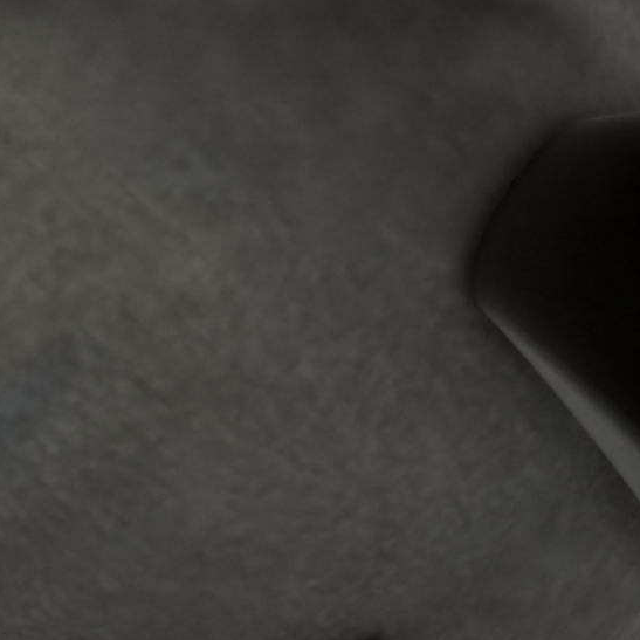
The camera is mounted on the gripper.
Checking: how far is point column 128, row 495 from my camera right now? Use cm. Answer: 10.0 cm
Point column 142, row 387 is how far from the camera? Use cm. Answer: 9.5 cm
camera to point column 576, row 524 distance pls
Use cm. Answer: 12.8 cm
What depth does the camera see point column 362, row 28 at? Use cm. Answer: 8.6 cm
How far back from the lens is point column 188, row 166? Use cm. Answer: 8.6 cm
Is it point column 538, row 571 or point column 71, row 572 that's closer to the camera? Answer: Point column 71, row 572
Checking: how far is point column 362, row 28 from point column 576, row 524? Use cm. Answer: 10.4 cm
